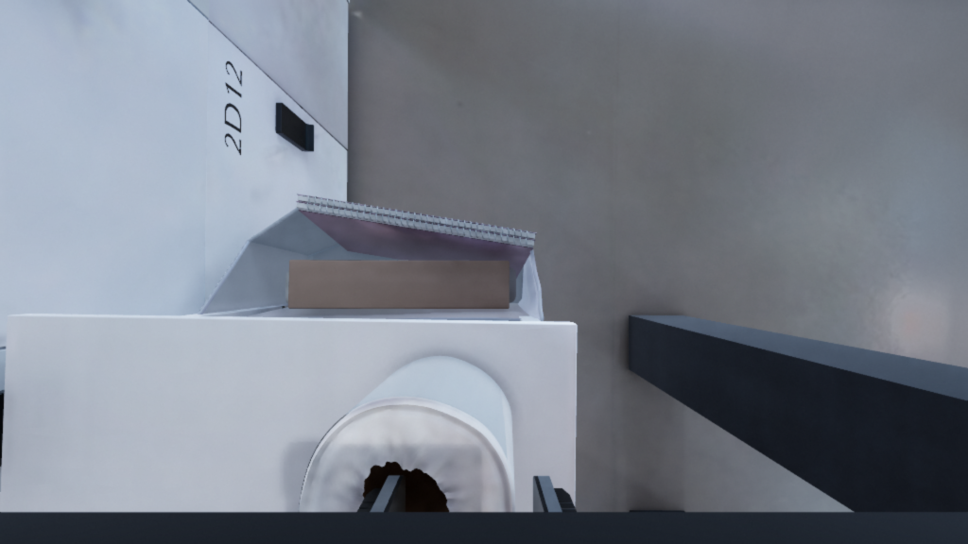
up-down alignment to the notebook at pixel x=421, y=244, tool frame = up by 145 millimetres
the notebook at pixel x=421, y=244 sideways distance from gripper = left by 81 millimetres
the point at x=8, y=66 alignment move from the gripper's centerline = left by 346 millimetres; up by 253 millimetres
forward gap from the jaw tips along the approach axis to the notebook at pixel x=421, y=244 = 383 millimetres
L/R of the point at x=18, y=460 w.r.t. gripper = left
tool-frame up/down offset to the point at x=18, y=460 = down by 31 millimetres
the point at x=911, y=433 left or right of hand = right
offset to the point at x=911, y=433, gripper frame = right by 378 millimetres; down by 38 millimetres; forward by 175 millimetres
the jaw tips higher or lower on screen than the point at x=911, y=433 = lower
